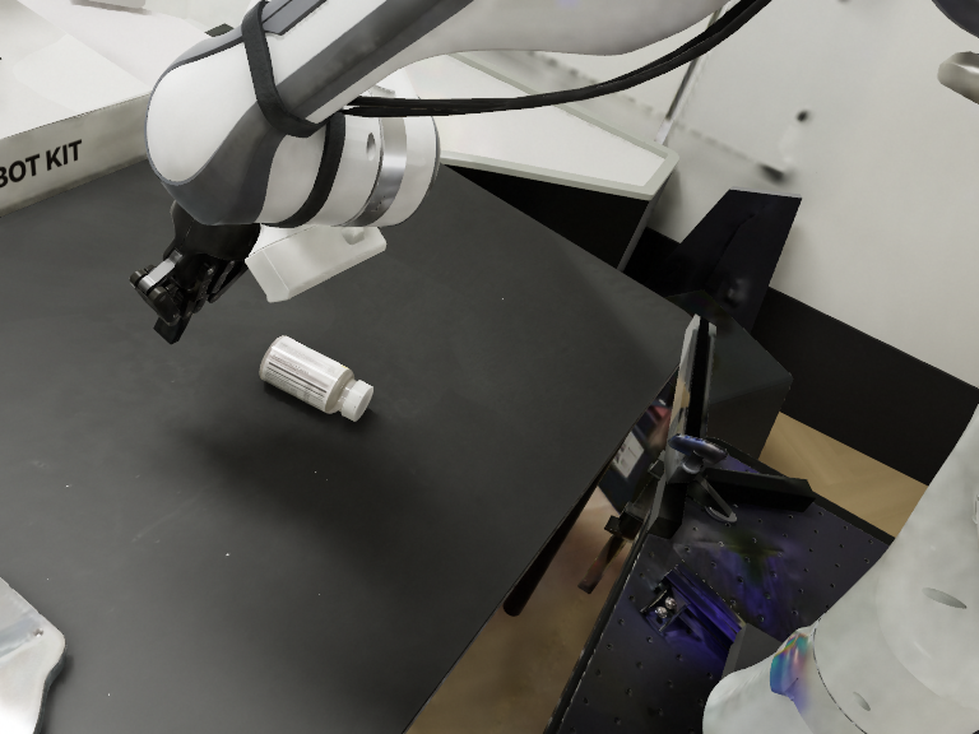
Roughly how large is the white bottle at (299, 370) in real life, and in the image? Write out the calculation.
Physical size ≈ 9.2 cm
Edges: (265, 353), (347, 395)
Size in the image = √((347 - 265)² + (395 - 353)²) = 92 px
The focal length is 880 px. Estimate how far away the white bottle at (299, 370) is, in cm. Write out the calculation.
Depth = focal length × physical size / size in the image = 880 × 9.2 / 92 = 88.0 cm
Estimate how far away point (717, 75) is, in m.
1.890
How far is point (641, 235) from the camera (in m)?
2.166
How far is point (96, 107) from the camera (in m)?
1.007
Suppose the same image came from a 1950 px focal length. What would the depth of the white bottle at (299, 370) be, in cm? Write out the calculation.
Depth = focal length × physical size / size in the image = 1950 × 9.2 / 92 = 195.0 cm
